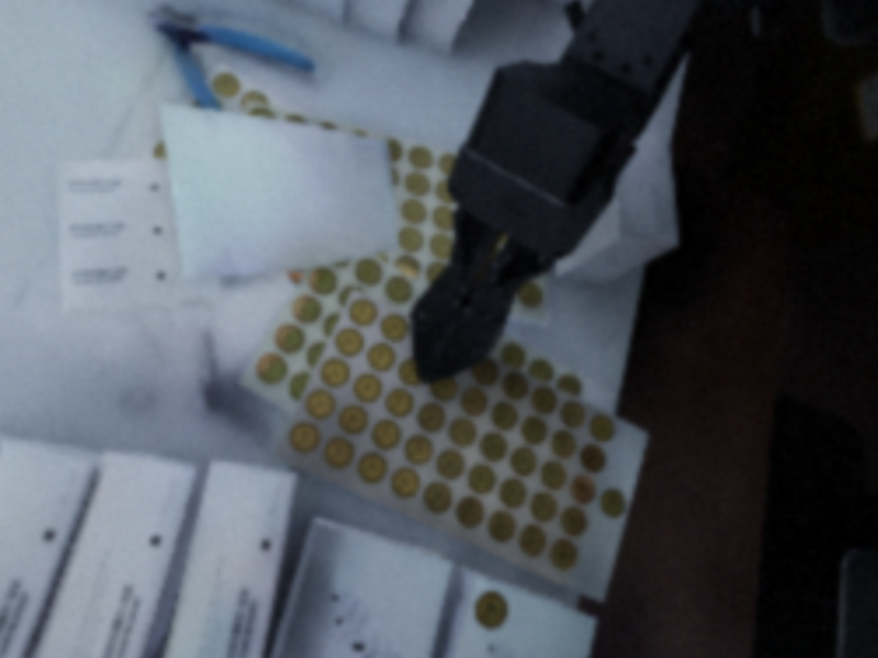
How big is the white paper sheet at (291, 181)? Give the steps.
Actual span ≈ 16.7 cm
Edge pixels: (171, 192), (391, 172)
Span in pixels = sqrt((391 - 171)^2 + (192 - 172)^2) = 221 px
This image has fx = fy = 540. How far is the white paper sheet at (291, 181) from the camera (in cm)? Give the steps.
Depth = focal length * actual span / span in pixels = 540 * 16.7 / 221 = 40.8 cm
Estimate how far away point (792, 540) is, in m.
0.80
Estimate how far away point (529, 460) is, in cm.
40.8
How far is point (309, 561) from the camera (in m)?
0.32
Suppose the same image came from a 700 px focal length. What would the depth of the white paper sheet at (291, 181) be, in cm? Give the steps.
Depth = focal length * actual span / span in pixels = 700 * 16.7 / 221 = 52.9 cm
